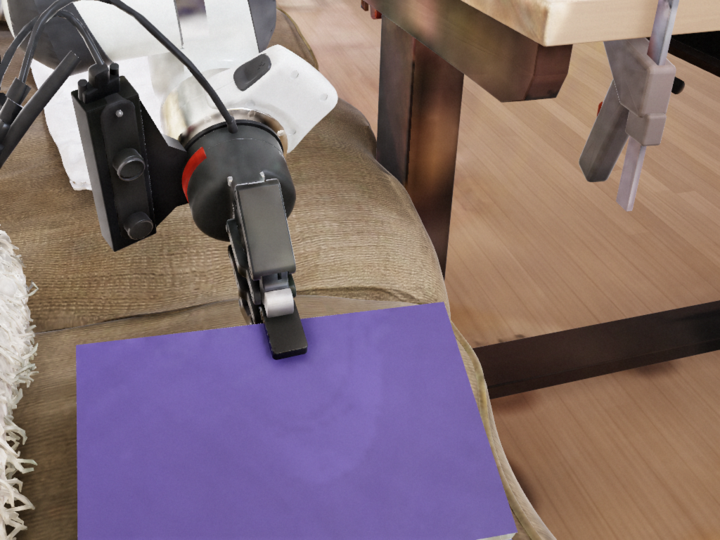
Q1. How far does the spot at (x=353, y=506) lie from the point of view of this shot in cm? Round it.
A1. 45

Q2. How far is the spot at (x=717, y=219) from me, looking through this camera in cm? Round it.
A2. 189

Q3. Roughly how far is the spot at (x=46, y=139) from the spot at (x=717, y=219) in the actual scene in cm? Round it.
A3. 150

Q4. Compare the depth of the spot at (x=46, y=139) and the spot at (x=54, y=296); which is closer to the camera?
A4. spot at (x=54, y=296)

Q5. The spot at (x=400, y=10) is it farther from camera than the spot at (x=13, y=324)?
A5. yes

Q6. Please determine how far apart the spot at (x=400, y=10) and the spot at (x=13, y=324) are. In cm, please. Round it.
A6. 50

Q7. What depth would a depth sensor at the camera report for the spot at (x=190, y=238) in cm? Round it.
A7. 78

